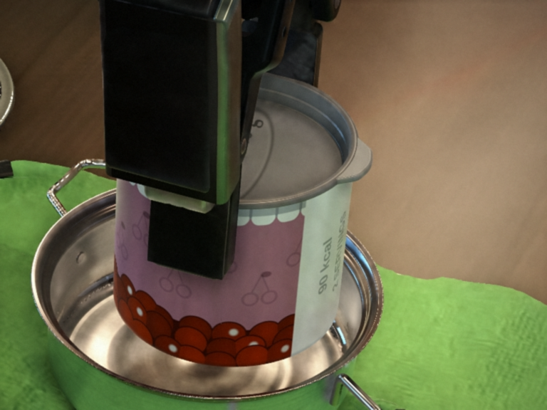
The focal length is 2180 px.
camera proximity the spot at (x=293, y=16) vs the spot at (x=455, y=104): The spot at (x=293, y=16).
estimated depth of the spot at (x=444, y=278): 68.0 cm.
camera range to the spot at (x=439, y=297): 67.4 cm.
depth excess of the spot at (x=97, y=49) over the spot at (x=238, y=201): 21.4 cm.
the spot at (x=518, y=47) distance to camera: 79.8 cm.
point-to-point distance the spot at (x=97, y=49)–the spot at (x=455, y=104): 12.7 cm.
the spot at (x=518, y=47) → the spot at (x=439, y=297) length: 15.6 cm.
